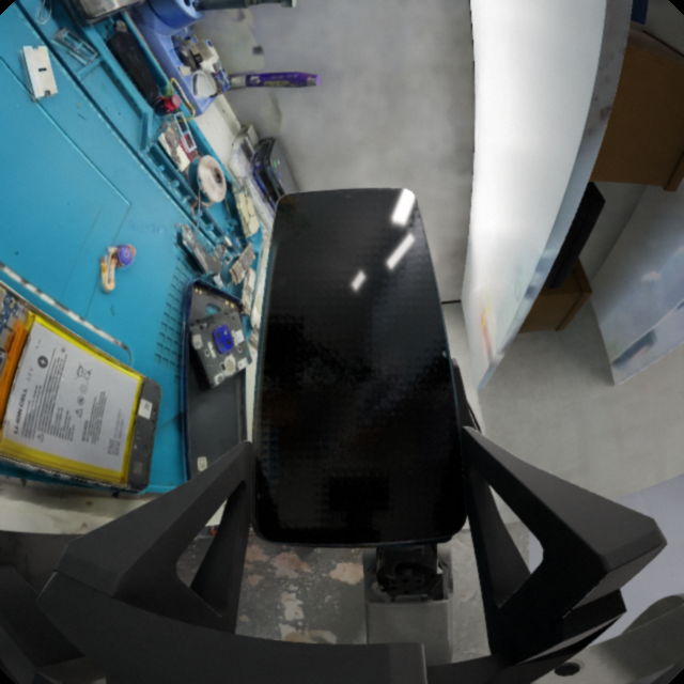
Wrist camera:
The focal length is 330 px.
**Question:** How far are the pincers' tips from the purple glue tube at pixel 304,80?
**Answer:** around 32.6 centimeters

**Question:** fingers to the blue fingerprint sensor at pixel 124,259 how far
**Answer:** around 18.2 centimeters

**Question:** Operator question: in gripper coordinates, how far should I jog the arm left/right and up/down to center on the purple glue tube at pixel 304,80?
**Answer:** left 4.7 centimeters; up 20.7 centimeters

